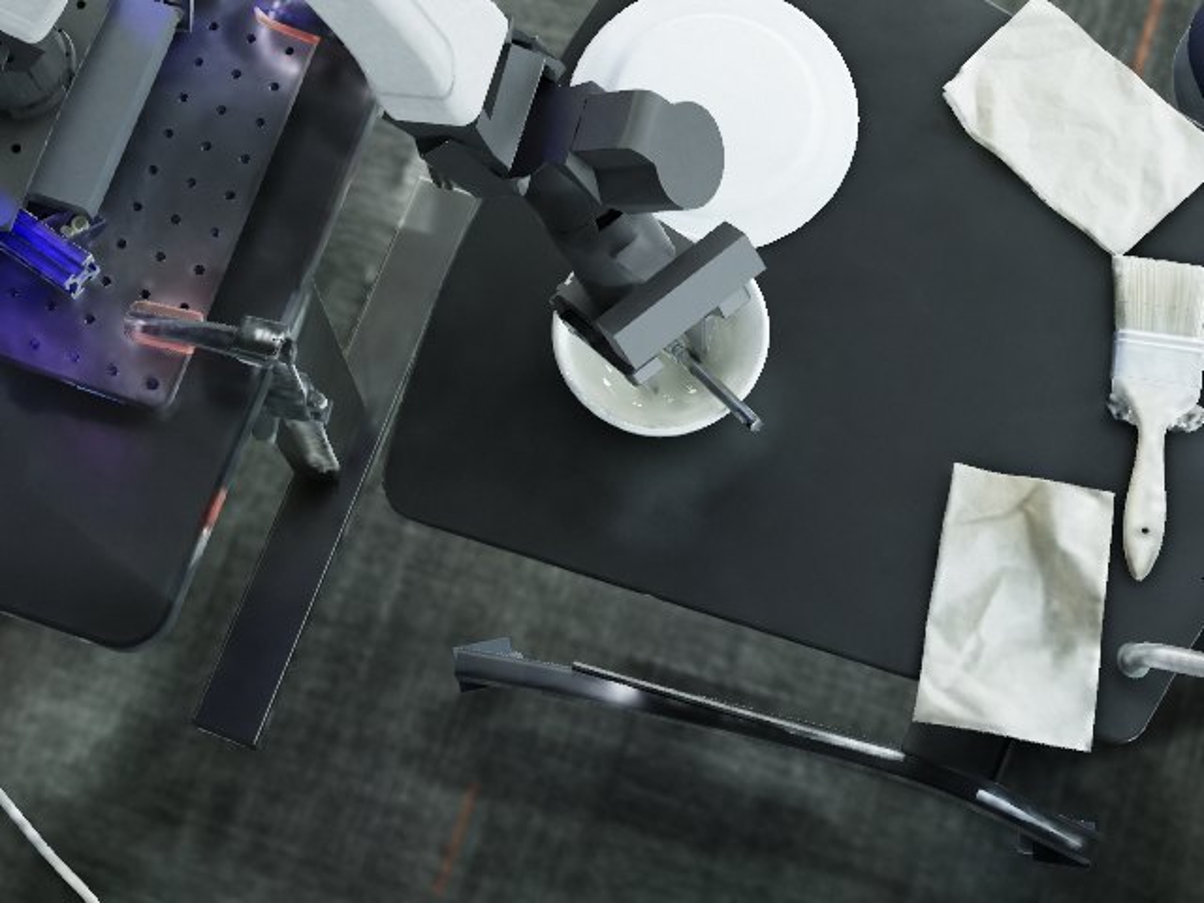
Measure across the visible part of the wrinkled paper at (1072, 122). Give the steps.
True size: about 16.5 cm
Endpoints: (983, 45), (1171, 208)
Size in the image = sqrt((1171 - 983)^2 + (208 - 45)^2) = 249 px
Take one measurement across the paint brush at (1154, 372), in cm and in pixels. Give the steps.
True size: about 19.7 cm
Endpoints: (1154, 260), (1154, 562)
Size in the image = 562 - 260 = 302 px
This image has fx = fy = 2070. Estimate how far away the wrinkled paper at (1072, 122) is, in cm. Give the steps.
Distance = focal length * true size / size in the image = 2070 * 16.5 / 249 = 137.2 cm
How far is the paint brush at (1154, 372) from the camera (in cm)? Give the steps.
Distance = focal length * true size / size in the image = 2070 * 19.7 / 302 = 135.0 cm
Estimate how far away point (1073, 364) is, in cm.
132.3
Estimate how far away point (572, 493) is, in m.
1.30
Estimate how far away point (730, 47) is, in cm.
136.9
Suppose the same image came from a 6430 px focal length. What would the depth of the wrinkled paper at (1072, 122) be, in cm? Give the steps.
Distance = focal length * true size / size in the image = 6430 * 16.5 / 249 = 426.1 cm
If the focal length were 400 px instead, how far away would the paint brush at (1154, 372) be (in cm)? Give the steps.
Distance = focal length * true size / size in the image = 400 * 19.7 / 302 = 26.1 cm
